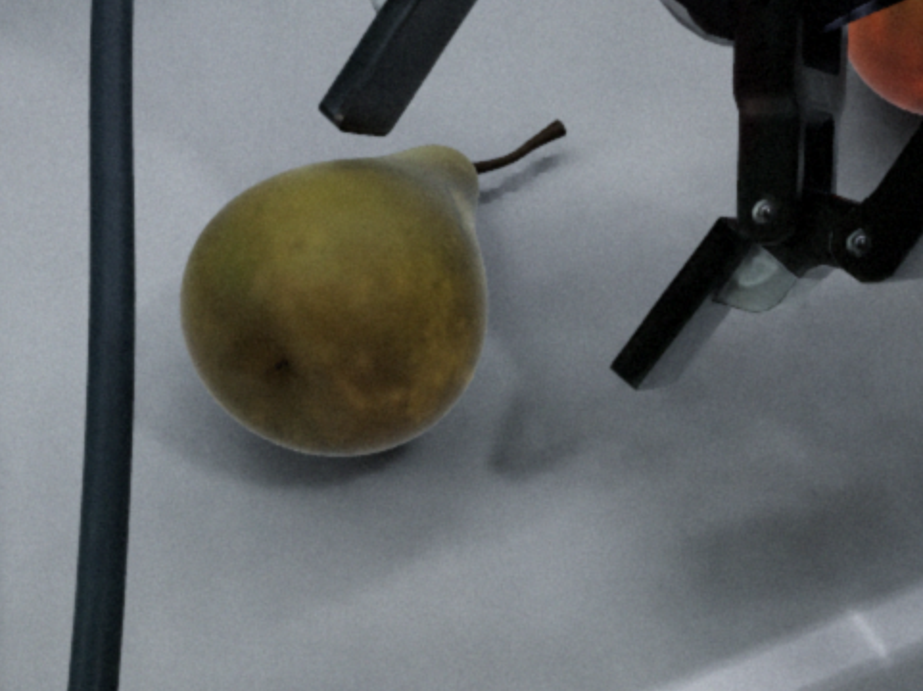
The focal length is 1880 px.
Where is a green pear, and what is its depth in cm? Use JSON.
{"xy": [369, 354], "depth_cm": 37.8}
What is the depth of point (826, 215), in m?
0.352
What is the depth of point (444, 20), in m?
0.401
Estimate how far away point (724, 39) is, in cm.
36.9
